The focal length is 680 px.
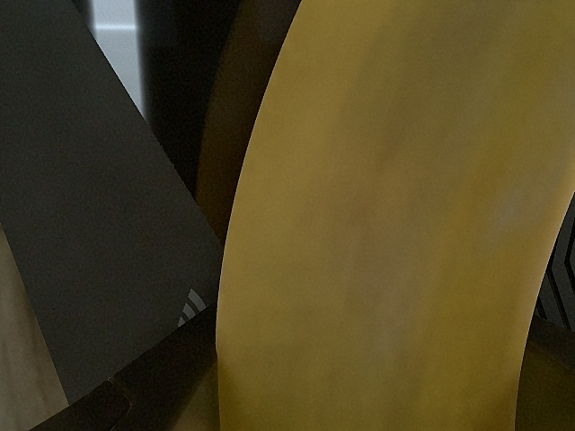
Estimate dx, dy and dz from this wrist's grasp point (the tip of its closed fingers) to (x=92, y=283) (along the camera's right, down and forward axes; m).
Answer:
(-0.042, -0.007, 0.003)

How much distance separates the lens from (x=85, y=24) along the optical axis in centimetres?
9.6

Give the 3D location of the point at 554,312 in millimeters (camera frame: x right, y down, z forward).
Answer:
(51, 19, 131)

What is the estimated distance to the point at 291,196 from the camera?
7.0 centimetres

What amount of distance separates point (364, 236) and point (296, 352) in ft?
0.050

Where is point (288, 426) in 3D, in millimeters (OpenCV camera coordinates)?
(0, 23, 74)

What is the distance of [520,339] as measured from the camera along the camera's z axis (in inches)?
3.00

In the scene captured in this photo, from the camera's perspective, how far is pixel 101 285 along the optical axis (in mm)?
114

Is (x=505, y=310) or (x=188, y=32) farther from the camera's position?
(x=188, y=32)

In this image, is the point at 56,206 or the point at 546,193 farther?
the point at 56,206

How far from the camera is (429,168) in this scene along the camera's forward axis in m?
0.062

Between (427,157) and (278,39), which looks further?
(278,39)

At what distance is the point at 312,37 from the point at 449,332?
1.28 inches

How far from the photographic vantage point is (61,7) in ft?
0.313

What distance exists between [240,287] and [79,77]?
45 millimetres

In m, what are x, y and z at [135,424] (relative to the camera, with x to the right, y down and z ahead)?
(-0.015, 0.020, 0.065)

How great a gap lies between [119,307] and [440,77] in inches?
2.95

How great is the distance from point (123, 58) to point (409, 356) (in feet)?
0.198

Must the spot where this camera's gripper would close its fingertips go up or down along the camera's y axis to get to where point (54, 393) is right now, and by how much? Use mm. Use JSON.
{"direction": "down", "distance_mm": 20}

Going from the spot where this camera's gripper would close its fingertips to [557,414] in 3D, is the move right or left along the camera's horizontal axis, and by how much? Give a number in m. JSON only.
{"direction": "right", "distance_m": 0.021}

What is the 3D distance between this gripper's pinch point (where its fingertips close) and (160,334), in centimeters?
3.2

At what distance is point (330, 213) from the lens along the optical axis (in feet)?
0.219

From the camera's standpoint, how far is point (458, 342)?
0.221 feet

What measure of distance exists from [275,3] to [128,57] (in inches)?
0.91

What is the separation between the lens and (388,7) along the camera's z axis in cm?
6.3
